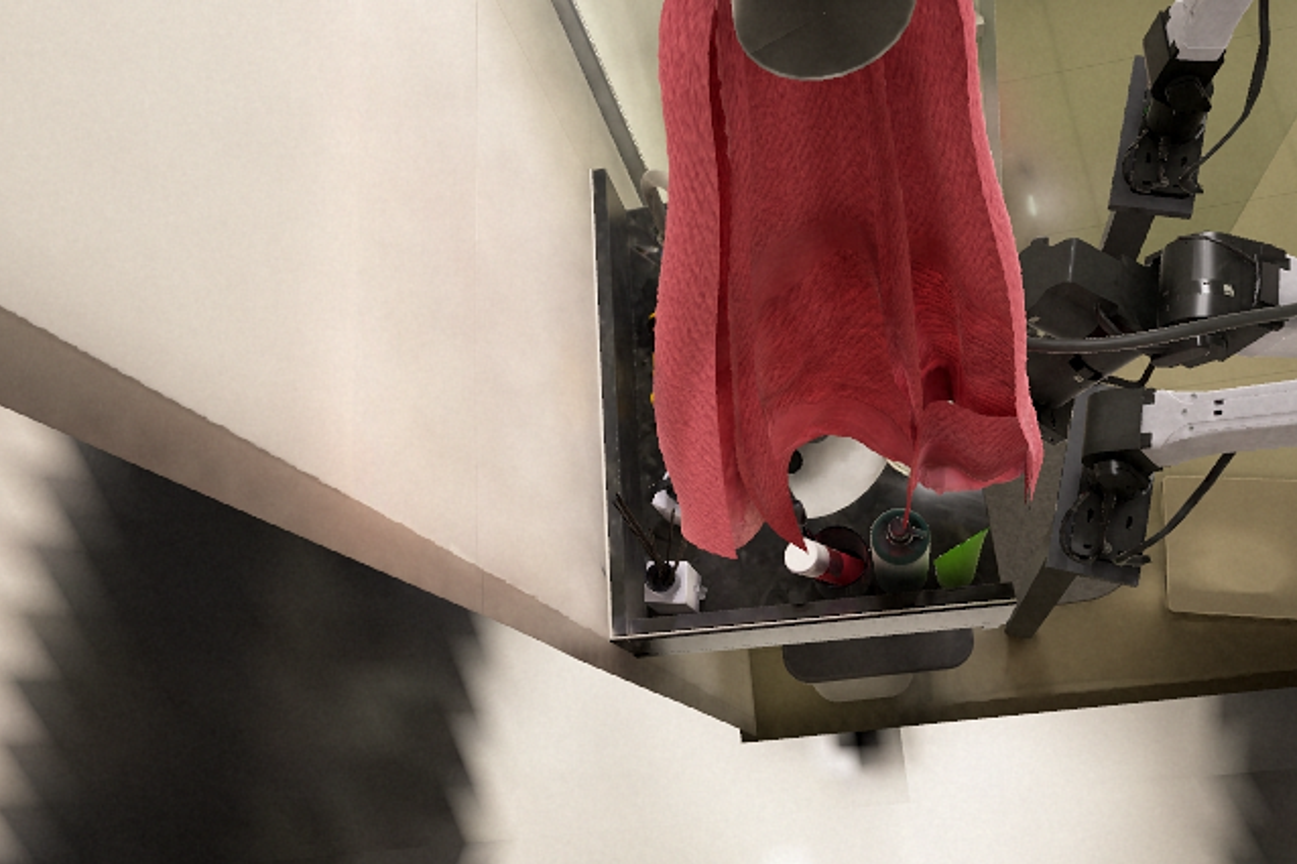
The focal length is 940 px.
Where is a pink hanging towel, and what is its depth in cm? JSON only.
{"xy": [903, 281], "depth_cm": 45.1}
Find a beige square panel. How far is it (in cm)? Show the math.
Pixel: (1212, 553)
Edge pixels: (1245, 478), (1245, 617)
Apparent size = 617 − 478 = 139 px
Actual size ≈ 27.9 cm
Depth = focal length × actual size / apparent size = 940 × 27.9 / 139 = 188.7 cm
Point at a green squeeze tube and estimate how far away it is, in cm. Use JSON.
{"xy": [956, 568], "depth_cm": 94.6}
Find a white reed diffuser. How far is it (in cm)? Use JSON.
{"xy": [659, 594], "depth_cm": 100.4}
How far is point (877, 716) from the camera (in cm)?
187.2
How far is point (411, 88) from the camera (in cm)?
68.7
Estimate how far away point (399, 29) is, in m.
0.681
